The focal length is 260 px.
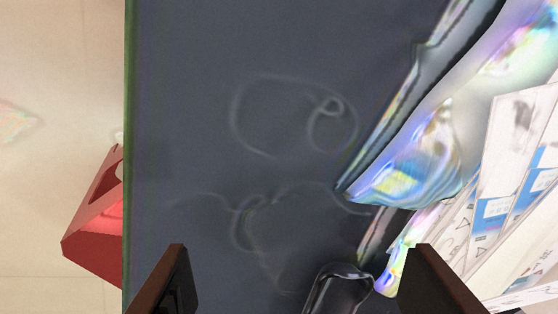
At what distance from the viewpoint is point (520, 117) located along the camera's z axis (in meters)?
0.16

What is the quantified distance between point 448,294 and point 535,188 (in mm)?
181

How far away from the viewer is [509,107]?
0.15 m

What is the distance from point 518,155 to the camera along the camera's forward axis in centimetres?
17.3

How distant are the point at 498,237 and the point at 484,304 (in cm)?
5.9

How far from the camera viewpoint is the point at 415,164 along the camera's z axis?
183mm

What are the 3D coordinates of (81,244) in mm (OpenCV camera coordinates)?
(-408, 181, 534)

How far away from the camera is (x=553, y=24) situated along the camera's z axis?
0.14 metres

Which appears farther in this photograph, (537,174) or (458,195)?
(458,195)

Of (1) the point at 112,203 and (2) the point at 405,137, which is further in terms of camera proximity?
(1) the point at 112,203

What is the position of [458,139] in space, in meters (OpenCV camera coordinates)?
(0.122, -0.012, 0.175)

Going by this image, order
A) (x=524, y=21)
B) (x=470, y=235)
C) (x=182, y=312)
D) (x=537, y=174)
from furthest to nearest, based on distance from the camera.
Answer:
(x=470, y=235) → (x=537, y=174) → (x=524, y=21) → (x=182, y=312)

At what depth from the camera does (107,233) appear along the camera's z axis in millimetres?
534

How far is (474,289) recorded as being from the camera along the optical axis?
0.23 meters

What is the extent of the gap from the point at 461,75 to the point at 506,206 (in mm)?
107

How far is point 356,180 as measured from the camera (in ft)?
0.67

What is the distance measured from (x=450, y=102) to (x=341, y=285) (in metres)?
0.19
